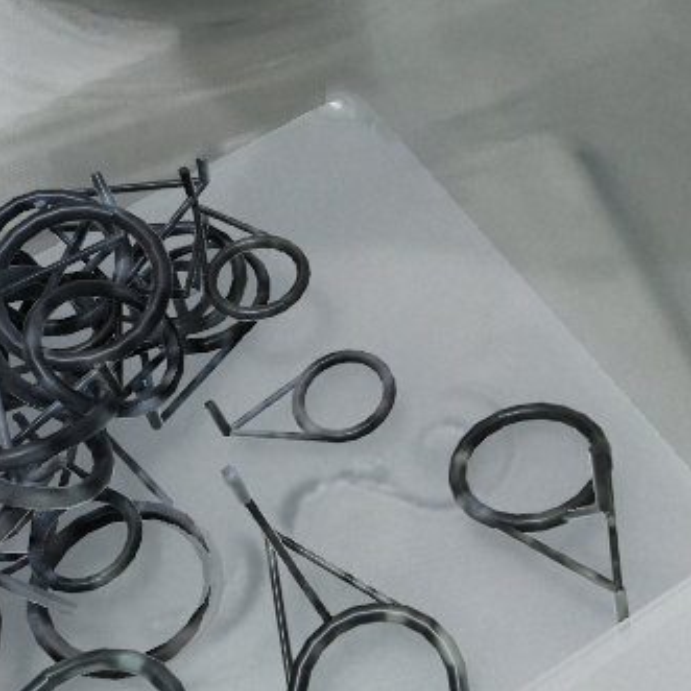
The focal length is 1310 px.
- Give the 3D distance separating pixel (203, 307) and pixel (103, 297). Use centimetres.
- Around 1.5 centimeters, point to point.
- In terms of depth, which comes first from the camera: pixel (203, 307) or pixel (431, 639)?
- Closer: pixel (431, 639)
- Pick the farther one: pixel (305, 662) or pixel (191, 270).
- That would be pixel (191, 270).
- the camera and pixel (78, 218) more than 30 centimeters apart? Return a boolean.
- false
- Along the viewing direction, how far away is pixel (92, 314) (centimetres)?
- 19.4 centimeters.
